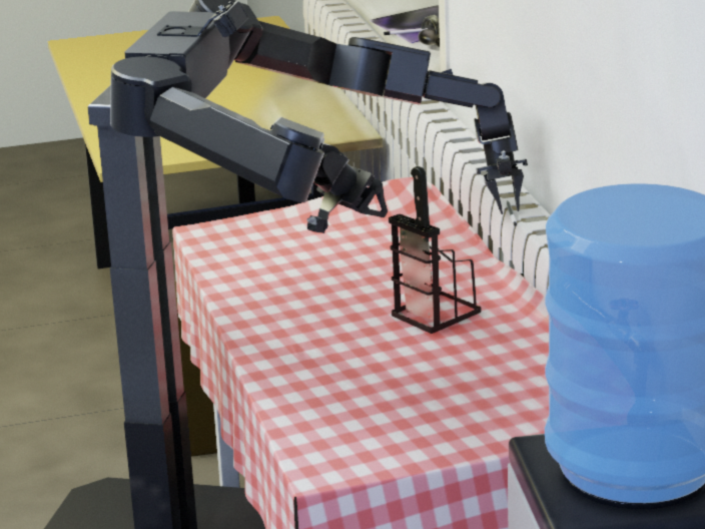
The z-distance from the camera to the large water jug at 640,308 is 2.61 metres.
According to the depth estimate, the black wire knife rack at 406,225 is 3.60 metres from the camera.
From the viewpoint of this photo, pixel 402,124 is 4.58 metres away.
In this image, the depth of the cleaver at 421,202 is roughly 3.56 metres.
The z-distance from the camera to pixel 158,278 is 3.65 metres.
